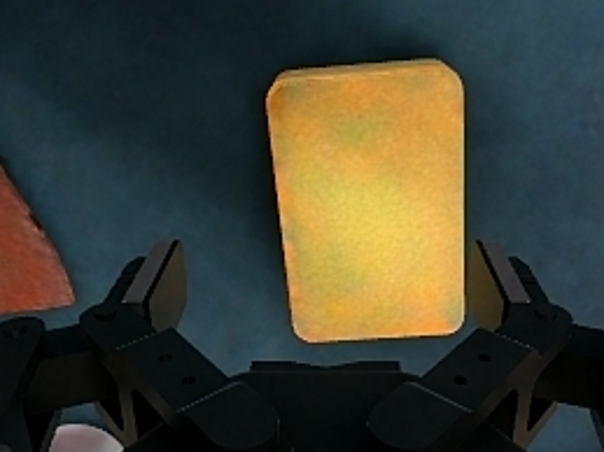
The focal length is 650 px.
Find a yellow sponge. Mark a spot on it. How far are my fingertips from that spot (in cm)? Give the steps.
Where the fingertips would meet: pixel (327, 258), depth ≈ 19.9 cm
Yellow sponge: pixel (385, 245), depth ≈ 24.9 cm
Forward = object depth − fingertip depth = 24.9 − 19.9 = 5.0 cm
Right of the fingertips ≈ 2.2 cm
Down from the fingertips ≈ -0.1 cm
Straight-line distance = √(forward² + right² + down²) = √(5.0² + 2.2² + (-0.1)²) = 5.5 cm
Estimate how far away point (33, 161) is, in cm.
26.8
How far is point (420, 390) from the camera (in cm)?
11.3
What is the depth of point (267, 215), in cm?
27.7
